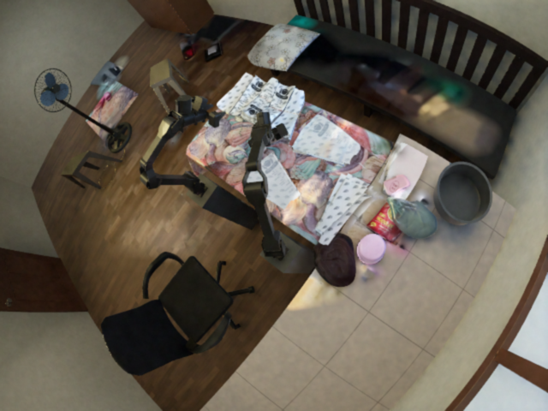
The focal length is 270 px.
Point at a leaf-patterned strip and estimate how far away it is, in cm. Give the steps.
Pixel: (328, 236)
Edges: (321, 243), (365, 193)
Size in pixels = √((365 − 321)² + (243 − 193)²) = 67 px
Real size ≈ 28.9 cm
Distance from the camera = focal length × real size ÷ size in pixels = 270 × 28.9 ÷ 67 = 116.5 cm
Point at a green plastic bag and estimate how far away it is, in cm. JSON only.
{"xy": [419, 215], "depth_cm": 99.0}
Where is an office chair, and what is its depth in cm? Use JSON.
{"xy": [156, 340], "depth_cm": 136.6}
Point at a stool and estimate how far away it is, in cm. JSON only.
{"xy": [161, 75], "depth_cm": 222.3}
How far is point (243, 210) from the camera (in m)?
1.768
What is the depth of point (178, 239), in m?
2.223
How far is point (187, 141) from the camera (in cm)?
245.3
